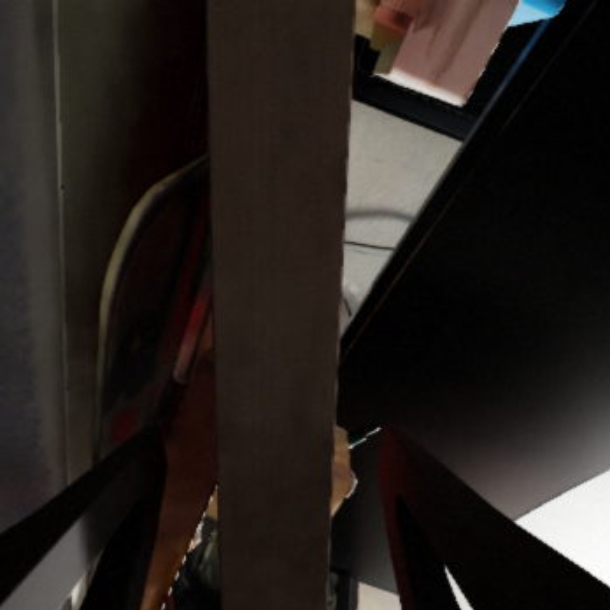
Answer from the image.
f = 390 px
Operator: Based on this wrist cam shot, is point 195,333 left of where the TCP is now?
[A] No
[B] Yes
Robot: [B]
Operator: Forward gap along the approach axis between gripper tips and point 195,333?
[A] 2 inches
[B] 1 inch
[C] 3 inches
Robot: [C]
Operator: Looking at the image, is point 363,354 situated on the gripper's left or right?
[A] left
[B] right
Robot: [B]
